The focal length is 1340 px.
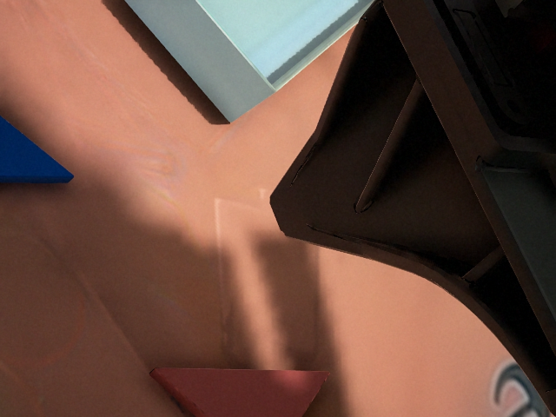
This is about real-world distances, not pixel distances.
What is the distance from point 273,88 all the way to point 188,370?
0.100 m

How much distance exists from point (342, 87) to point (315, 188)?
31mm

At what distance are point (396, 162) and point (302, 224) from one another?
41 mm

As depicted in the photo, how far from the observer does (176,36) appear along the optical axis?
0.450 metres

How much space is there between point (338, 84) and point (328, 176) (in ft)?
0.087

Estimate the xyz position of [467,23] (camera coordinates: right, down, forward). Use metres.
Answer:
(0.038, -0.037, 0.272)

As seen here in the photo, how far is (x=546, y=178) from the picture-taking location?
0.266 metres

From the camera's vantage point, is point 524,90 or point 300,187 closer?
point 524,90

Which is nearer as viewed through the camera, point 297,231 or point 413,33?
point 413,33

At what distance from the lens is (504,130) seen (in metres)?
0.259

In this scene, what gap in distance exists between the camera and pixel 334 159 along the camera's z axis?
1.041ft

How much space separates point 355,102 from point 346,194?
2.2 centimetres

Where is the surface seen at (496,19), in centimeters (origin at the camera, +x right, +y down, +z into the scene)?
(4.6, -4.0, 28.4)

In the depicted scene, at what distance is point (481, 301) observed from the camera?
25.8 cm

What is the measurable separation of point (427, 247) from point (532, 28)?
0.170 ft

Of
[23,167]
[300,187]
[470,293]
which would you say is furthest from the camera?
[23,167]

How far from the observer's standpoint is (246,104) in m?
0.449

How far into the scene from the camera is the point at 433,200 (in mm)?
289

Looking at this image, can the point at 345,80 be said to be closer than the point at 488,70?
No

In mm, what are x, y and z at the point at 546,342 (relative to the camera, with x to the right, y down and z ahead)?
(50, 25, 252)

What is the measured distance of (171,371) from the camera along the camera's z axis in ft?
1.279

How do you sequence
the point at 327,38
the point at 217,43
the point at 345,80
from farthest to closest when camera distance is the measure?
1. the point at 327,38
2. the point at 217,43
3. the point at 345,80

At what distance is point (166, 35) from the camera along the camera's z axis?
45.3cm
